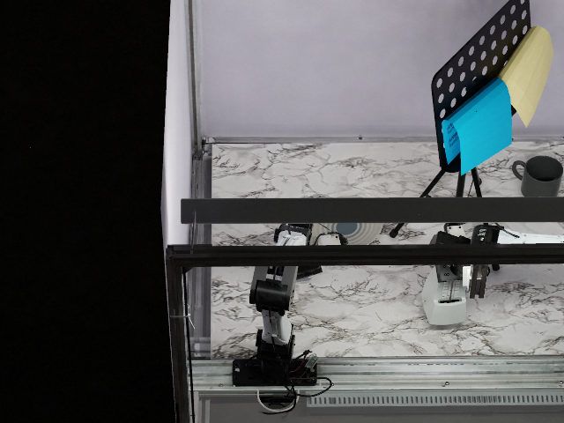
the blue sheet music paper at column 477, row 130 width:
0.20 m.
